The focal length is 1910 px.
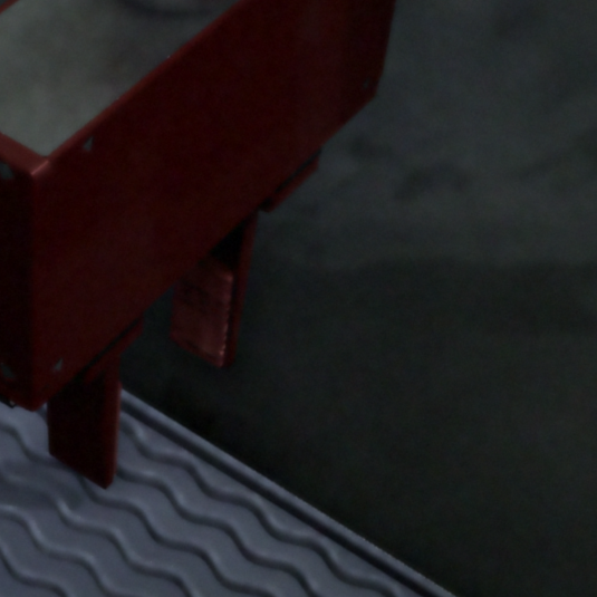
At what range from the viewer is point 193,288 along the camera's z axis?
59.0cm

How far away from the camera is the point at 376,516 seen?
59.3 centimetres

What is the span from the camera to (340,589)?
57.1 centimetres

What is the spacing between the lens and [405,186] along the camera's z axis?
2.287 ft

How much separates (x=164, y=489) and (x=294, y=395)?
6.1 centimetres

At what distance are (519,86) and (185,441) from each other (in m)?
0.224

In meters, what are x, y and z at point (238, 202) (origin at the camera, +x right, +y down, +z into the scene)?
(-0.016, -0.026, 0.521)

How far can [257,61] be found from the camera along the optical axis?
0.486 meters

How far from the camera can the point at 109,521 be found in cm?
57.8

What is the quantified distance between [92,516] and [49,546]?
19 millimetres

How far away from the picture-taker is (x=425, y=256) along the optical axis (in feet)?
2.210

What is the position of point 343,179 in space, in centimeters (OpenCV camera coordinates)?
(1.6, -4.3, 69.7)

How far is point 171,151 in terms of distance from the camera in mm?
468

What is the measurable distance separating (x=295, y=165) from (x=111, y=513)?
12.3 centimetres

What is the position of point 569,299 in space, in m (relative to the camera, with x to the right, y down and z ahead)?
(0.094, 0.000, 0.666)

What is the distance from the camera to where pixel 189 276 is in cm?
58.8
